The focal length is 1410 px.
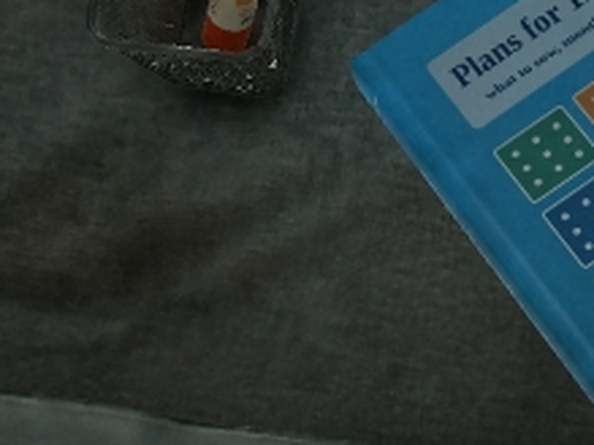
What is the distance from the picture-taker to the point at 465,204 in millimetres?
563

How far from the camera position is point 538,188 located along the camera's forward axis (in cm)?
55.5

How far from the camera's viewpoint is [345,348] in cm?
79.1

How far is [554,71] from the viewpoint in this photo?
22.58 inches

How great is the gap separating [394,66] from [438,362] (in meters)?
0.22

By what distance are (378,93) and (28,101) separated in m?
0.33

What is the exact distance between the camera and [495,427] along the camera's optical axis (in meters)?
0.74

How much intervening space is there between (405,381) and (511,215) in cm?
23.0

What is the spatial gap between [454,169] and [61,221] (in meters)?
0.34

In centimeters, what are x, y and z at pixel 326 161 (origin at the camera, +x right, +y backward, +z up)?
(1.7, -82.1, 3.5)

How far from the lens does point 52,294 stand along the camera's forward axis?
2.777 feet

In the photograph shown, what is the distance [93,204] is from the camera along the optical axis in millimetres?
850

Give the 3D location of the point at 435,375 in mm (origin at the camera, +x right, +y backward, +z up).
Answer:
(74, -759, -83)

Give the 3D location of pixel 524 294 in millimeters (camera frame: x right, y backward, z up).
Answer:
(88, -541, -28)

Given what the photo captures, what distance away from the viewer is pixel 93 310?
846 millimetres

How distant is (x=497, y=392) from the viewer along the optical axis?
744mm
